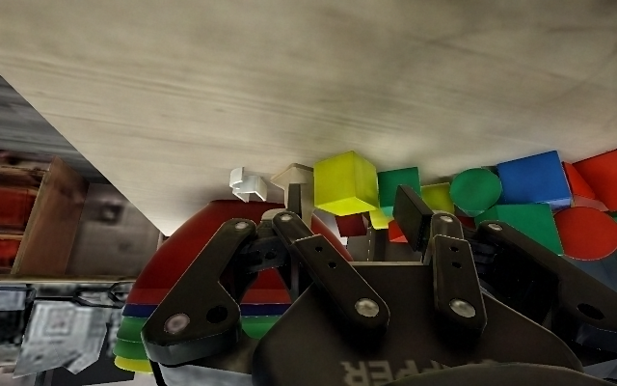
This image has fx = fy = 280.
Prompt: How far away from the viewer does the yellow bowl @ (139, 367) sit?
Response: 0.163 m

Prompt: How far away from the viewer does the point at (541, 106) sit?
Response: 0.125 m

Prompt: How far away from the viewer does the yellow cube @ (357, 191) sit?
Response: 0.155 m

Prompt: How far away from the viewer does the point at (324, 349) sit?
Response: 0.069 m

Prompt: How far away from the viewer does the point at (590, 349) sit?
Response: 0.078 m

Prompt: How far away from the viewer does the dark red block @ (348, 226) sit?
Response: 0.304 m

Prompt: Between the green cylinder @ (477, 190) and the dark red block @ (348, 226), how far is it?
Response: 0.145 m

